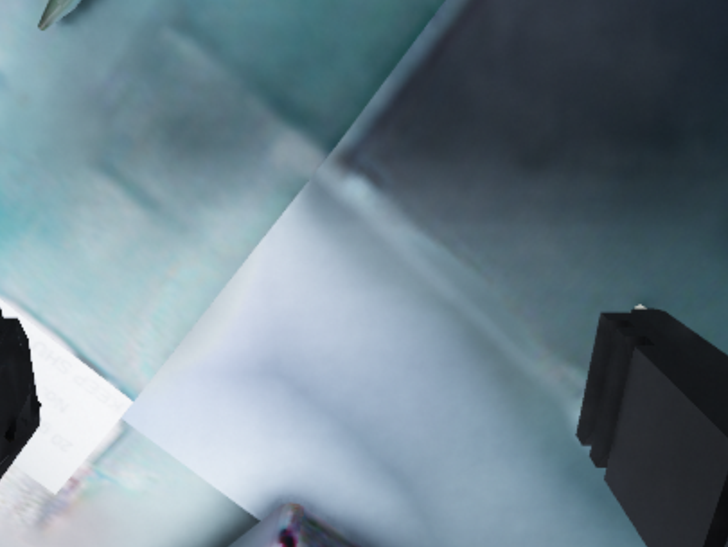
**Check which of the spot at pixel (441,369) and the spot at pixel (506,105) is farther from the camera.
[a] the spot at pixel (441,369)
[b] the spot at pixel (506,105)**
a

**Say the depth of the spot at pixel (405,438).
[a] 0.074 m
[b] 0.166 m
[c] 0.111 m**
b

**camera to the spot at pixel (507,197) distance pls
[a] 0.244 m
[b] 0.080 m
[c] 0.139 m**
c

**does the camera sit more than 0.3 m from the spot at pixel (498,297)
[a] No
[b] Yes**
a

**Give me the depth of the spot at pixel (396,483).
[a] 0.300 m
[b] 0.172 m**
b

